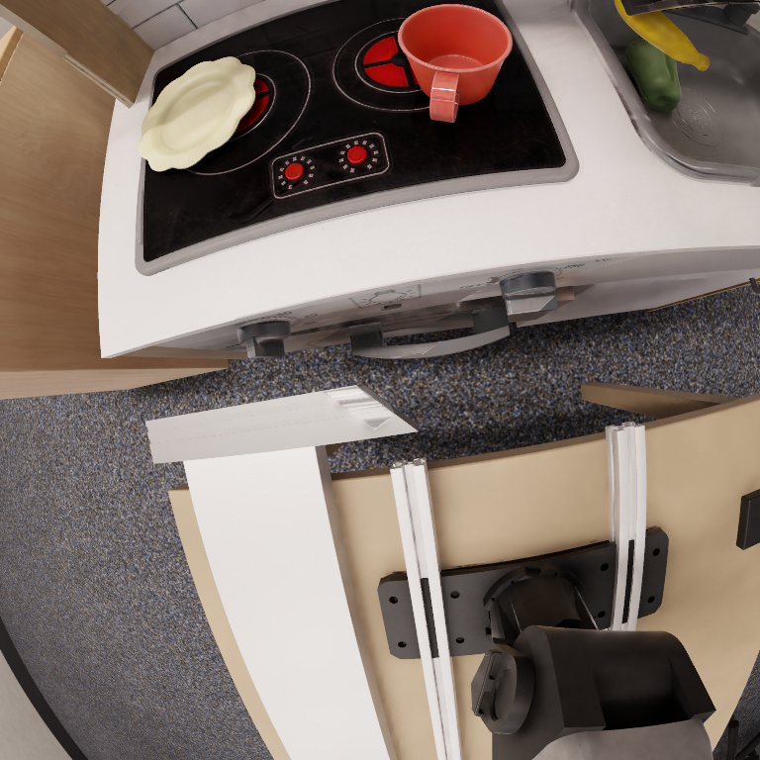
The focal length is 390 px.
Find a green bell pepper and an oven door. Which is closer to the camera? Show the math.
Green bell pepper: pixel (658, 66), depth ≈ 17.4 cm
Oven door: pixel (492, 309), depth ≈ 27.3 cm
Compare the depths: 17.4 < 27.3
Answer: green bell pepper
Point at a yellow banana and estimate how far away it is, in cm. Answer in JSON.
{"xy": [643, 24], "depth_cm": 10.5}
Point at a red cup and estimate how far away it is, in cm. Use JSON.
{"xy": [435, 42], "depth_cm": 16.8}
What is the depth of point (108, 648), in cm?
91.7
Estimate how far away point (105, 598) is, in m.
0.90
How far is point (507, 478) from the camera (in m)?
0.23
